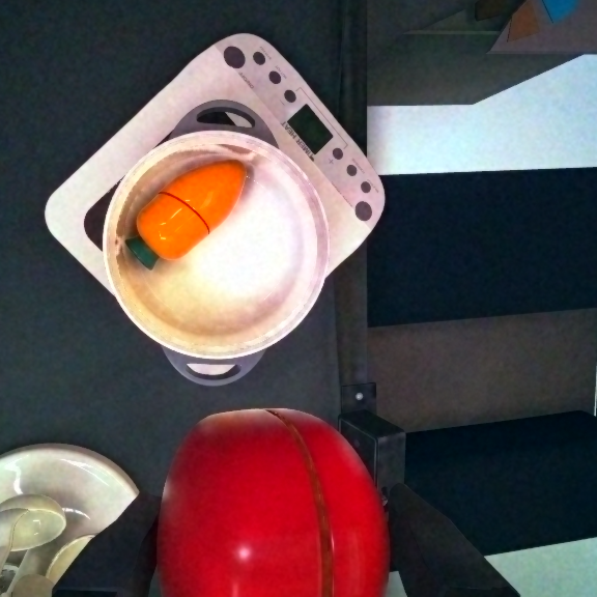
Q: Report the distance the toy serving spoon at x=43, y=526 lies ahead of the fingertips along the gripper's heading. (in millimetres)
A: 95 millimetres ahead.
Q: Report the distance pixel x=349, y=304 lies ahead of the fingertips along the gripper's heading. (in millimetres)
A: 216 millimetres ahead.
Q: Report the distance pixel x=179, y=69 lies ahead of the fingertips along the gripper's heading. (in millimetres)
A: 277 millimetres ahead.
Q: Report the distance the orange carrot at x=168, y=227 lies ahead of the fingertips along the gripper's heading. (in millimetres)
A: 160 millimetres ahead.
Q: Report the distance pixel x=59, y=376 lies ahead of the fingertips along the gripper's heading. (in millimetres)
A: 165 millimetres ahead.
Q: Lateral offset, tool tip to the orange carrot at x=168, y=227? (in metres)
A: Maybe 0.051 metres to the left.
